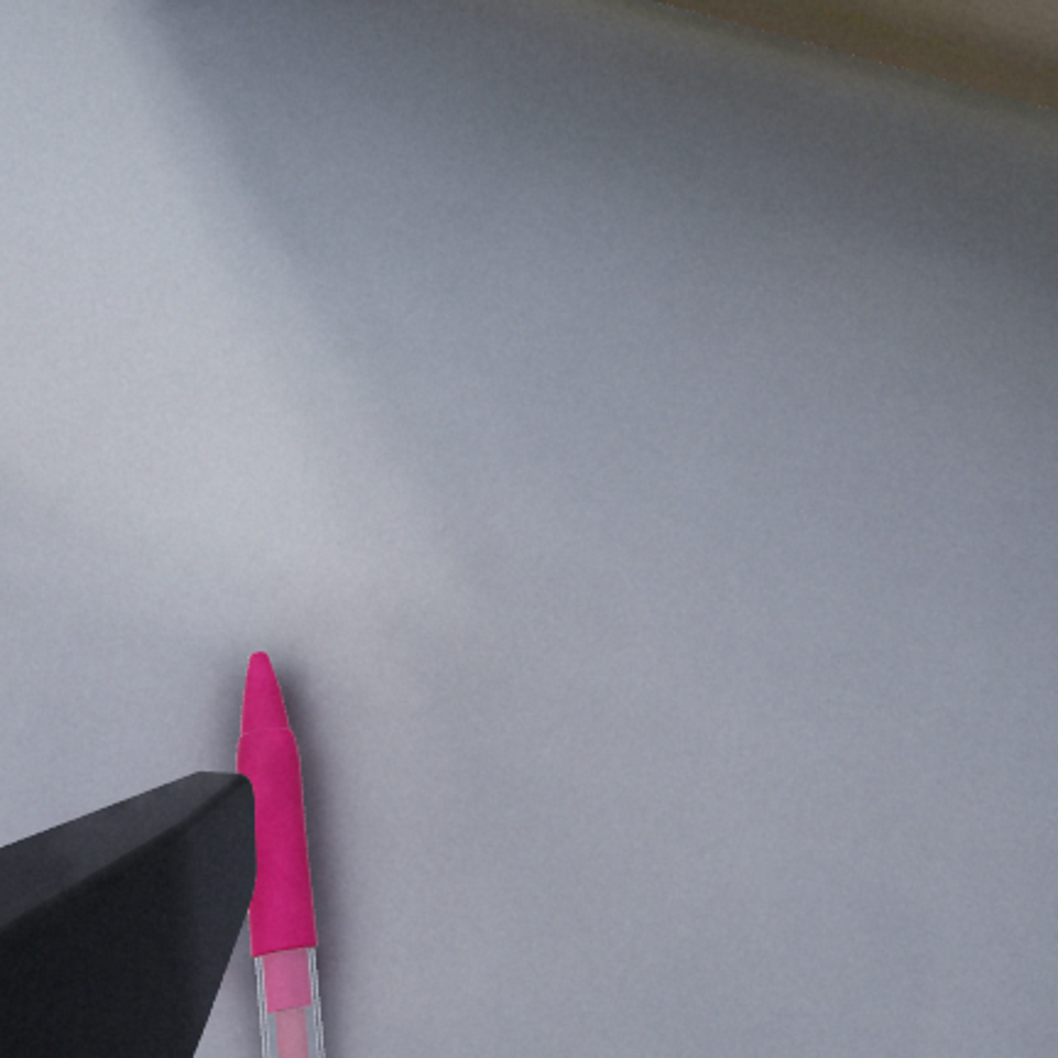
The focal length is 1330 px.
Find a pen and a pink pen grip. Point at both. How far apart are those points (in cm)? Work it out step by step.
Pen: pixel (282, 1037), depth: about 23.4 cm
Pink pen grip: pixel (270, 924), depth: about 24.0 cm
Offset across the image: about 1.8 cm
Depth offset = 24.0 - 23.4 = 0.6 cm
Total distance = sqrt(offset across the image^2 + depth offset^2) = sqrt(1.8^2 + 0.6^2) = 1.9 cm
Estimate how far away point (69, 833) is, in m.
0.087
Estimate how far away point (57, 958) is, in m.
0.076
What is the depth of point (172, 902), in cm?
8.9
